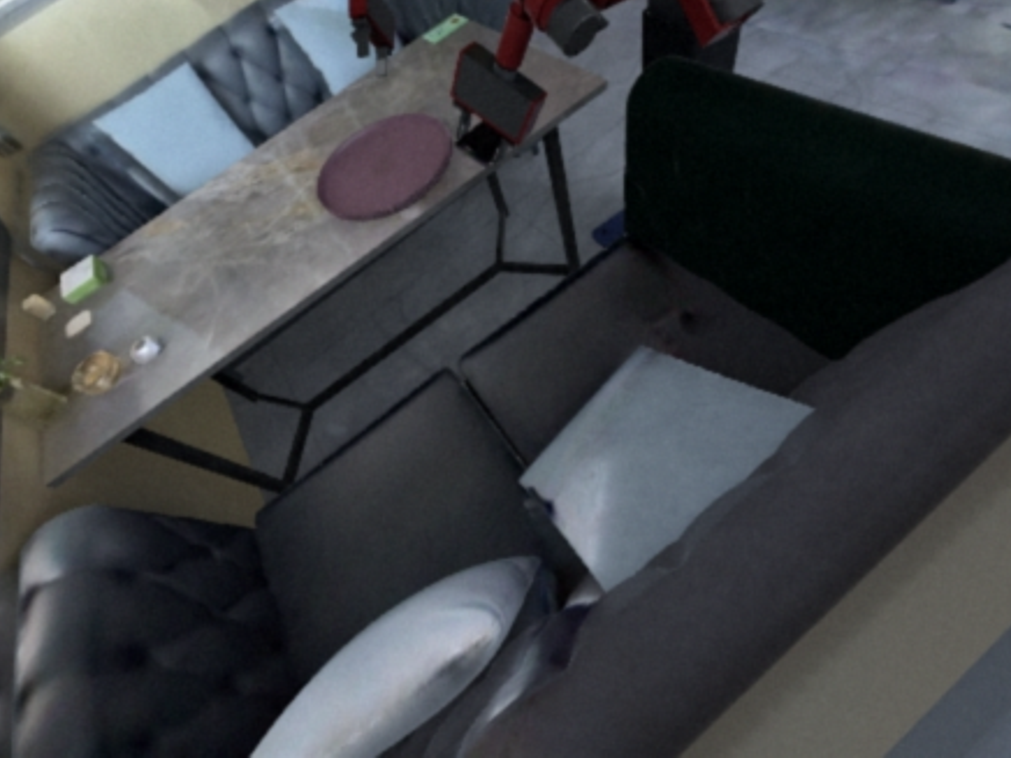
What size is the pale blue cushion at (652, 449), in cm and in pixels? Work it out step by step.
Real size ≈ 37.4 cm
Edges: (561, 532), (730, 379)
Size in pixels = √((730 - 561)² + (532 - 379)²) = 228 px
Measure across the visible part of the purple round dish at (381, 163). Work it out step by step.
Real size ≈ 35.5 cm
Edges: (318, 197), (449, 132)
Size in pixels = √((449 - 318)² + (197 - 132)²) = 146 px
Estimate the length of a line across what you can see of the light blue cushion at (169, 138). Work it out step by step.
Real size ≈ 37.2 cm
Edges: (140, 162), (216, 102)
Size in pixels = √((216 - 140)² + (162 - 102)²) = 97 px
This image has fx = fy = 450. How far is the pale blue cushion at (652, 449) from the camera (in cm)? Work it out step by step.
Depth = focal length × real size / size in pixels = 450 × 37.4 / 228 = 73.8 cm
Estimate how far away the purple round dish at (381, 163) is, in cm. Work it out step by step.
Depth = focal length × real size / size in pixels = 450 × 35.5 / 146 = 109.4 cm
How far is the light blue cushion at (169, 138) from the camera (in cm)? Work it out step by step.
Depth = focal length × real size / size in pixels = 450 × 37.2 / 97 = 172.6 cm
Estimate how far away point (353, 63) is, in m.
1.885
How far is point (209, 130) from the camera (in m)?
1.780
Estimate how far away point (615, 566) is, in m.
0.628
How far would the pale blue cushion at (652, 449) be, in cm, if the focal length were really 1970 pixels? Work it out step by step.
Depth = focal length × real size / size in pixels = 1970 × 37.4 / 228 = 323.1 cm
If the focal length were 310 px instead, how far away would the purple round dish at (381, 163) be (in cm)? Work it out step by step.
Depth = focal length × real size / size in pixels = 310 × 35.5 / 146 = 75.4 cm
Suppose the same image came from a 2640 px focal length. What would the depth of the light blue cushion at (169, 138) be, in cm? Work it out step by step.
Depth = focal length × real size / size in pixels = 2640 × 37.2 / 97 = 1012.5 cm
